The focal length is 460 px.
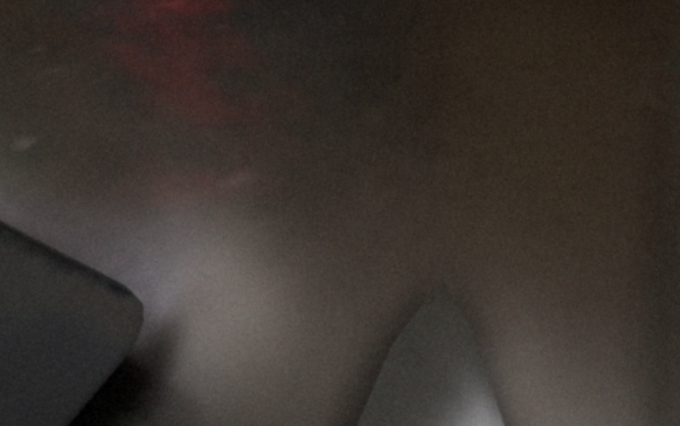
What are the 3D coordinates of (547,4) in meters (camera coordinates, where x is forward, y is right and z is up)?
(0.187, 0.083, 0.082)

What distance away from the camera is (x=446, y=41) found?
173mm

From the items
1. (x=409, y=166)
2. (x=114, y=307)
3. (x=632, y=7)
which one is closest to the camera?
(x=114, y=307)

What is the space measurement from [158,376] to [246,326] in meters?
0.019

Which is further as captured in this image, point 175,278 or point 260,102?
point 260,102

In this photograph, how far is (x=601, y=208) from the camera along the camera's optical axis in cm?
10.7

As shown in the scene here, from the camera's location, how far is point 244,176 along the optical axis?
0.127 meters

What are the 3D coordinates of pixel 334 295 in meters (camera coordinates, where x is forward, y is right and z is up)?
(0.096, -0.001, -0.017)

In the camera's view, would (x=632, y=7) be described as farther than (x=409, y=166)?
Yes

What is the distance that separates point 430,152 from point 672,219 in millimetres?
58

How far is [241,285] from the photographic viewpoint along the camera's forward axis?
10.0cm

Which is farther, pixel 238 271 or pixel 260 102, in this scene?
pixel 260 102

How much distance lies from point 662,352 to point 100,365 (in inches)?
3.80

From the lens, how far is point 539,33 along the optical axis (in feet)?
0.561

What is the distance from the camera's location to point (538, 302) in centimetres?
9.1

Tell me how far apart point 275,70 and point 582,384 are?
138 millimetres

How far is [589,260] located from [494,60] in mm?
88

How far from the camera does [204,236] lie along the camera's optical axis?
0.368ft

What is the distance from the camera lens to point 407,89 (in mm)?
152

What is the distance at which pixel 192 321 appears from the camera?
3.73 inches

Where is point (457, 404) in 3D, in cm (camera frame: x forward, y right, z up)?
(6.6, 1.7, -2.8)

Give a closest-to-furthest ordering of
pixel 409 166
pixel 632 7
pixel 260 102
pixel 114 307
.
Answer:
pixel 114 307, pixel 409 166, pixel 260 102, pixel 632 7

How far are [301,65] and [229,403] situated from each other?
125mm
